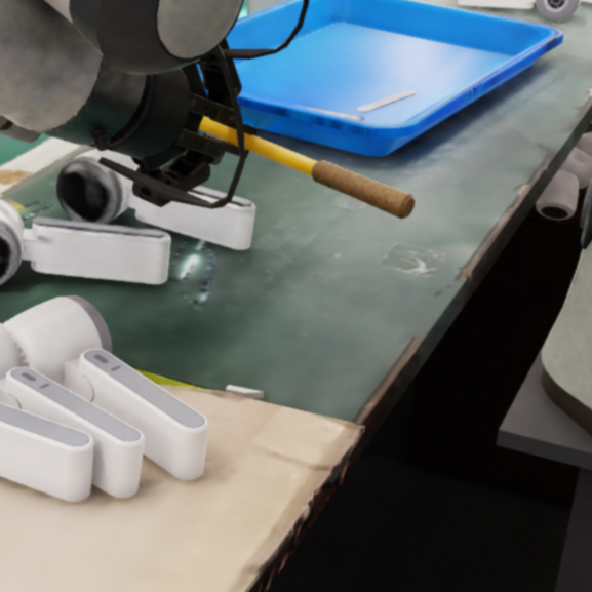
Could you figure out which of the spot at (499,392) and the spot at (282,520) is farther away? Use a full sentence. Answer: Of the spot at (499,392) and the spot at (282,520), the more remote from the camera is the spot at (499,392).
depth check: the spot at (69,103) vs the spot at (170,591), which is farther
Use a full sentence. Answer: Measured from the camera, the farther of the spot at (69,103) and the spot at (170,591) is the spot at (69,103).
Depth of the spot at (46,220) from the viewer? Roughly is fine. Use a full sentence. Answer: The estimated depth of the spot at (46,220) from the camera is 98 cm.
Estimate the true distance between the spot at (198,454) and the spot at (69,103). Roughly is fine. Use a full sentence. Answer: The actual distance between the spot at (198,454) and the spot at (69,103) is close to 23 cm.
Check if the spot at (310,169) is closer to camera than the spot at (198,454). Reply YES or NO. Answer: NO
